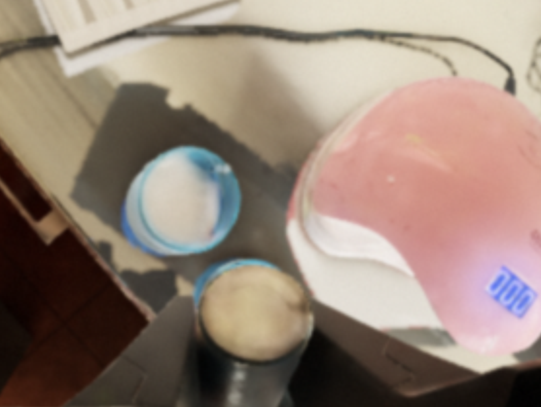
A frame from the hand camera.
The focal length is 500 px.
> Depth estimate for the blue gel jar @ (197,209), please. In inches, please.
10.2 in.
> What's the camera depth reading for the pink nail curing lamp @ (489,217)? In inches, please.
10.4 in.
> the depth at the point at (322,113)? In inches, please.
13.8 in.
> Farther one, the point at (368,363) or the point at (512,217)?
The point at (512,217).
> what depth is the point at (390,199) at
In inches, please.
11.1 in.
> Give the depth of the point at (111,335) relative to the camera. In inches, please.
41.6 in.
